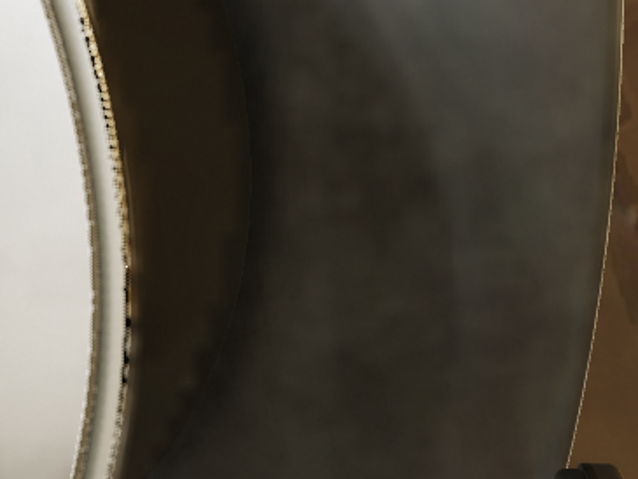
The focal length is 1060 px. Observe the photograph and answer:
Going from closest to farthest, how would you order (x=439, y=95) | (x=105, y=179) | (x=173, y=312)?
(x=105, y=179) < (x=173, y=312) < (x=439, y=95)

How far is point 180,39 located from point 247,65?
0.051 metres

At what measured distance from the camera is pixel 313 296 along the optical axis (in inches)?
10.06

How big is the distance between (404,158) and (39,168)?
0.282 feet

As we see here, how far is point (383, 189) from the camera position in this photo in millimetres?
247

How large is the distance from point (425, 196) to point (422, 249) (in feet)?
0.041

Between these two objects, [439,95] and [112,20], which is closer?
[112,20]

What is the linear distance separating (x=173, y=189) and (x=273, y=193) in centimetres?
7.0

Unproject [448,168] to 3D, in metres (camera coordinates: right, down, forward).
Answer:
(0.030, -0.016, 0.244)

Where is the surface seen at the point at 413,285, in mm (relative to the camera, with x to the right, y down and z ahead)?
(22, 11, 250)

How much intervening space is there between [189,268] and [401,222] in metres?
0.067

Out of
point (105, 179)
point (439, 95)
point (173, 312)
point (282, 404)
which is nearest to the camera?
point (105, 179)

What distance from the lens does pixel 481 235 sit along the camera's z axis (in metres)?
0.245

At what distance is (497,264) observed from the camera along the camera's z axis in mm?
246

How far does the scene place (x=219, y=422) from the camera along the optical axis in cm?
26.6

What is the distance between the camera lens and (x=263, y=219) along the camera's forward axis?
254mm

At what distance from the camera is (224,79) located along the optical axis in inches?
8.75

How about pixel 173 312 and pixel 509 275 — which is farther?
pixel 509 275

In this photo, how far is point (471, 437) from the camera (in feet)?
0.837

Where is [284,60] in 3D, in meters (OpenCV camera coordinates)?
(-0.008, -0.041, 0.246)

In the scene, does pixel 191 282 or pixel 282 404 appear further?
pixel 282 404

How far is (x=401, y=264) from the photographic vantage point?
250 millimetres

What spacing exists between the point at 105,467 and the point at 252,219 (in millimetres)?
110
